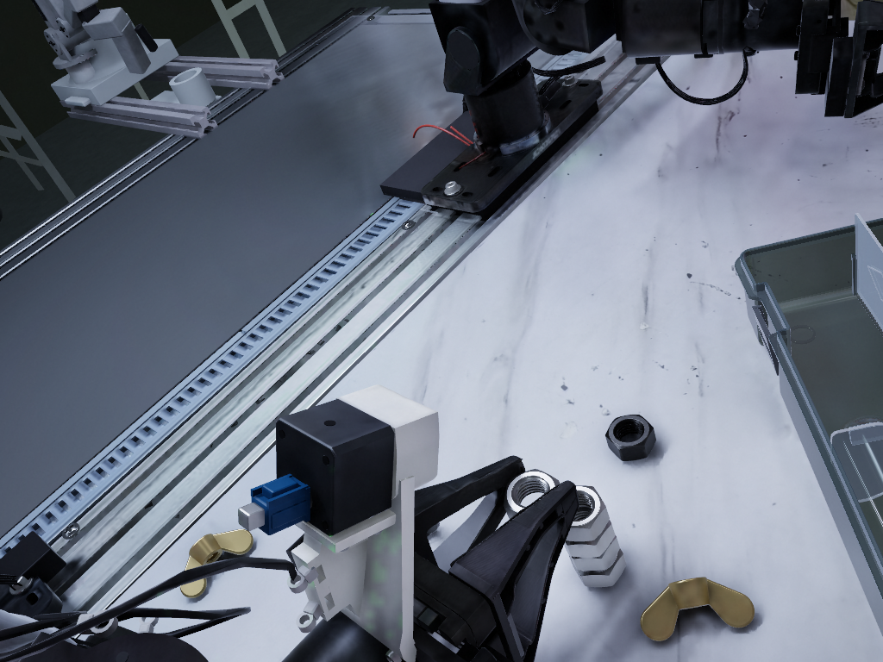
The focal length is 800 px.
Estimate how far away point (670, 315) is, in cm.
51.6
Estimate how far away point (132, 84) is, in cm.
119.6
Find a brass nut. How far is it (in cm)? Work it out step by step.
Pixel: (223, 541)
Endpoints: (189, 554), (252, 536)
Size in the image = sqrt((252 - 189)^2 + (554 - 536)^2) = 66 px
True size: about 3.7 cm
Depth = focal length * true size / size in the image = 800 * 3.7 / 66 = 44.8 cm
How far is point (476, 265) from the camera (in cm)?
62.7
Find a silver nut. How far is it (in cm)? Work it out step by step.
Pixel: (580, 552)
Endpoints: (570, 554), (614, 533)
Size in the image = sqrt((614 - 570)^2 + (554 - 533)^2) = 49 px
True size: about 2.3 cm
Depth = focal length * true size / size in the image = 800 * 2.3 / 49 = 37.6 cm
